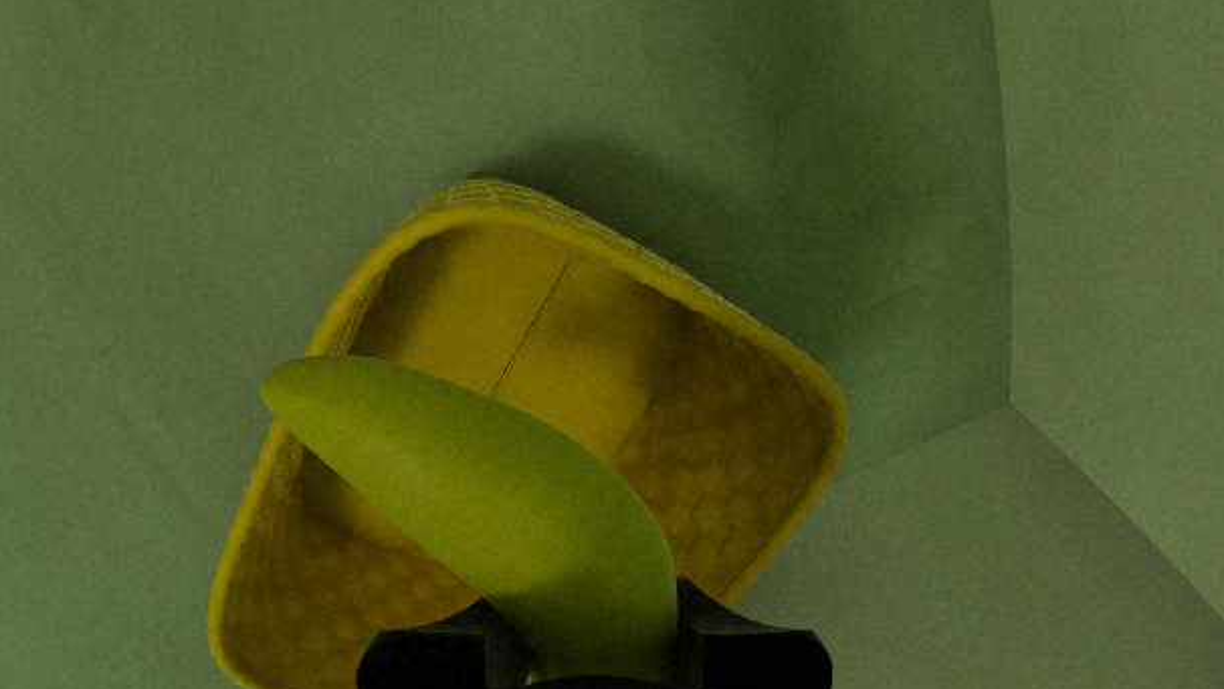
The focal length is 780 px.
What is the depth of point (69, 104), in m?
0.232
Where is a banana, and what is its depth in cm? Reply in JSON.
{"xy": [415, 437], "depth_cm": 12.4}
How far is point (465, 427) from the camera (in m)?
0.130
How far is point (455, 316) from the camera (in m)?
0.314
